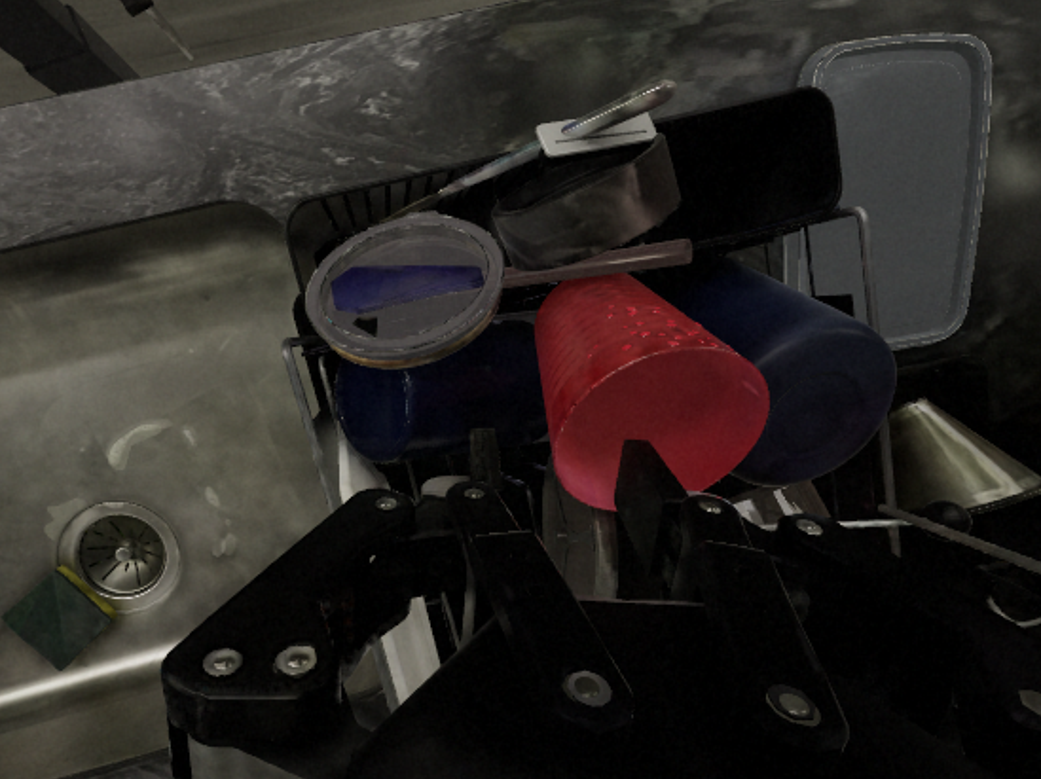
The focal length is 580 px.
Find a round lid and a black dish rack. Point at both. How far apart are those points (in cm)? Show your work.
Round lid: pixel (401, 317), depth: about 25.0 cm
Black dish rack: pixel (850, 486), depth: about 32.8 cm
Difference across the image: about 26.1 cm
Depth difference = 32.8 - 25.0 = 7.8 cm
Distance = sqrt(difference across the image^2 + depth difference^2) = sqrt(26.1^2 + 7.8^2) = 27.2 cm
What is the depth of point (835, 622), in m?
0.119
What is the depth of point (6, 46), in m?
0.625
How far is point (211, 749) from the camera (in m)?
0.076
